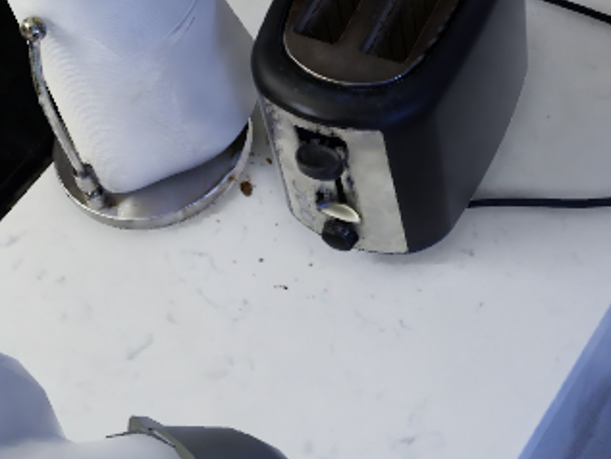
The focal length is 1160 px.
What distance is the paper towel holder at x=89, y=195 from the camera at?
around 97.2 cm
Please compute the straight-line distance between the surface at x=263, y=409 and the black toaster at x=376, y=95.
around 26.3 cm
Tell me how far into the scene the toaster power cord at x=579, y=8 sits, measured from the camera.
around 102.6 cm
Next: the surface at x=263, y=215 or the surface at x=259, y=53, which is closer to the camera?
the surface at x=259, y=53
What distance separates the black toaster at x=376, y=95 from the camera?
around 77.9 cm
